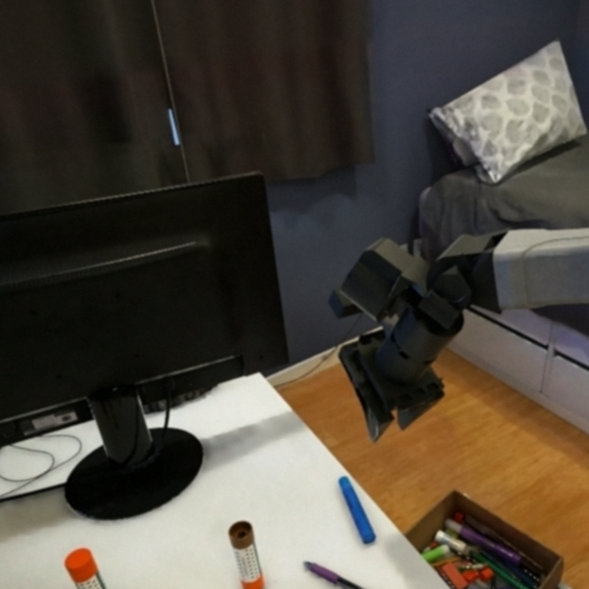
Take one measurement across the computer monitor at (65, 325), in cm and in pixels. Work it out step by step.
True size ≈ 44.7 cm
Edges: (46, 206), (97, 520)
Apparent size = √((97 − 46)² + (520 − 206)²) = 318 px
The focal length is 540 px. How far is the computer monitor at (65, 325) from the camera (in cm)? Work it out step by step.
Depth = focal length × true size / apparent size = 540 × 44.7 / 318 = 75.9 cm
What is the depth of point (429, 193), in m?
2.285
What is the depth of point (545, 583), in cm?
88.2
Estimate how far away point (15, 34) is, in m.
1.277
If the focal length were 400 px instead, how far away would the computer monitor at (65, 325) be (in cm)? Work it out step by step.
Depth = focal length × true size / apparent size = 400 × 44.7 / 318 = 56.2 cm
